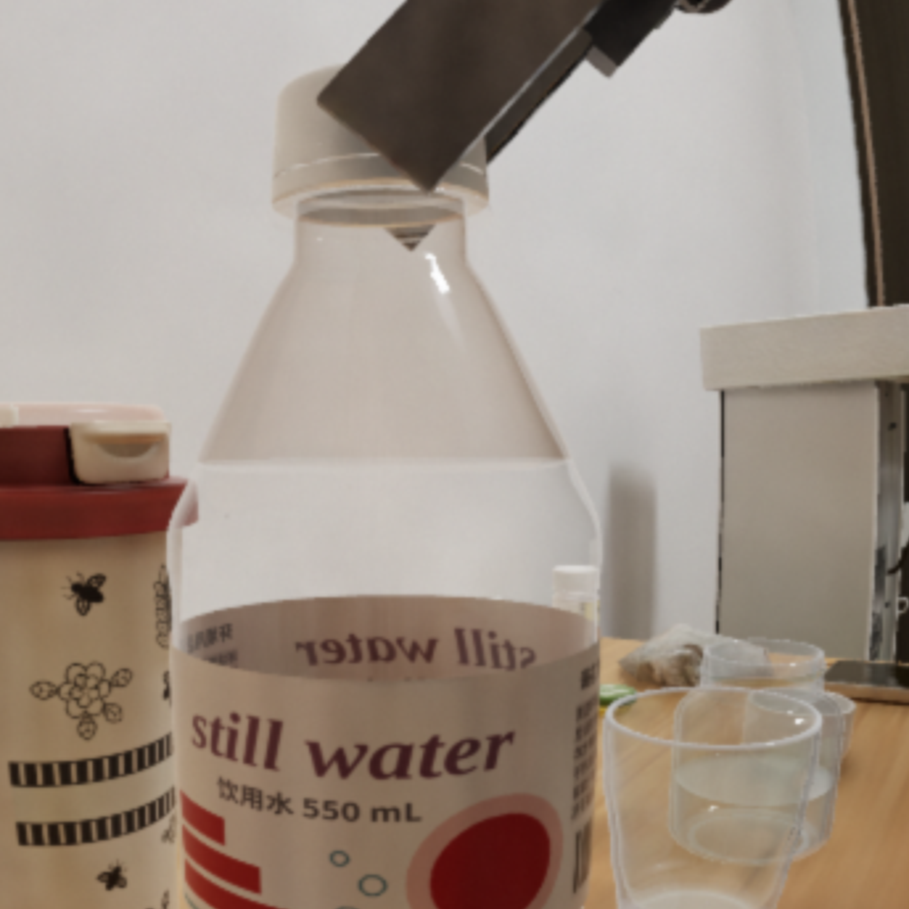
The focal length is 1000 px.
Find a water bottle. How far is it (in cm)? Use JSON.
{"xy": [373, 500], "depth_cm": 11.4}
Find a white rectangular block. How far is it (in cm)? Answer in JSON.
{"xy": [886, 336], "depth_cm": 81.3}
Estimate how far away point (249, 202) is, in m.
0.614
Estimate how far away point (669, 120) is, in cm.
121.9
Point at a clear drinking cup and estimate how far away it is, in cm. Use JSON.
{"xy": [738, 817], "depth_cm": 28.7}
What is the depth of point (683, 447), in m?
1.223
